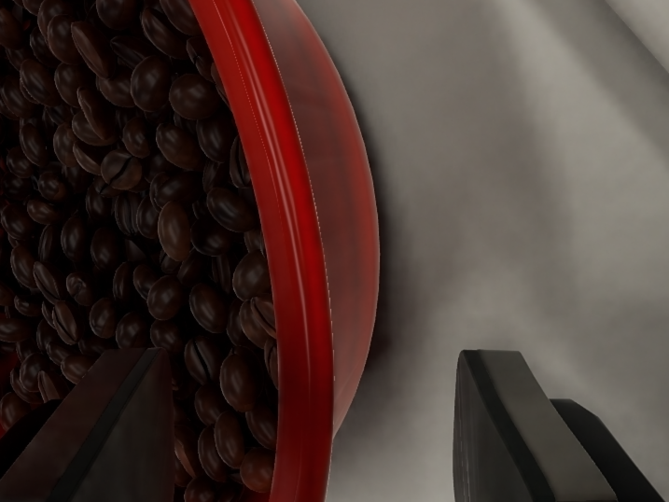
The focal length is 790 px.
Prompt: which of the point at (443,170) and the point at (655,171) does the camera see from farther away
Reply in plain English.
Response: In terms of distance to the camera, between the point at (443,170) and the point at (655,171) the larger belongs to the point at (443,170).

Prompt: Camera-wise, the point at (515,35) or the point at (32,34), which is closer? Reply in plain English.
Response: Looking at the point at (515,35) and the point at (32,34), the camera sits closer to the point at (515,35).

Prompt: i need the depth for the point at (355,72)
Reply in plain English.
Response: The photo places the point at (355,72) at a depth of 14.3 cm.

